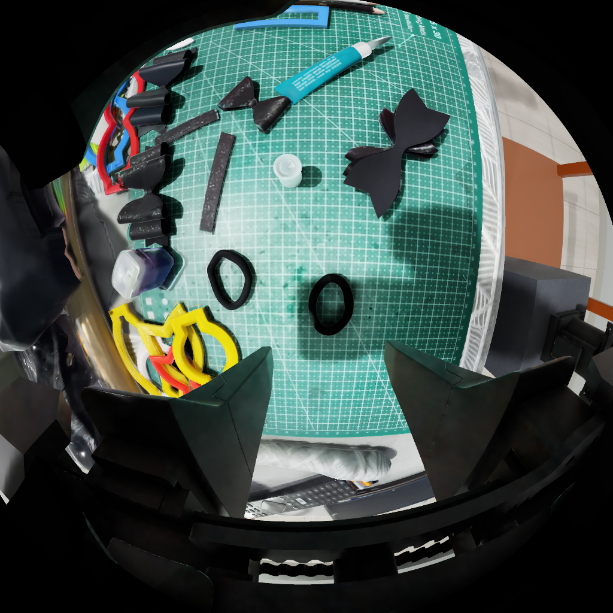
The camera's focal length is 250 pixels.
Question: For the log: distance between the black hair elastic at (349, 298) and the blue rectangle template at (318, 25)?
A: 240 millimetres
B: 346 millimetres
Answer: A

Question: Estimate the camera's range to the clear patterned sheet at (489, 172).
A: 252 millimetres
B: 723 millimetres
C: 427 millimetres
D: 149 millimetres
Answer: D

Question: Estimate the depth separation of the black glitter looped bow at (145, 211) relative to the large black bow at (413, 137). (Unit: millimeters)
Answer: 21 millimetres.

